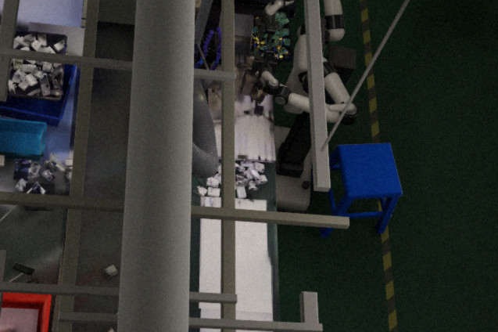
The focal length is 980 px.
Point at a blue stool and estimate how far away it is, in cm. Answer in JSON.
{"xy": [374, 180], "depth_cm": 501.2}
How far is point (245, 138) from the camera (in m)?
4.561
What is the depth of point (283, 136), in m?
5.308
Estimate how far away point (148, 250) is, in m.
2.776
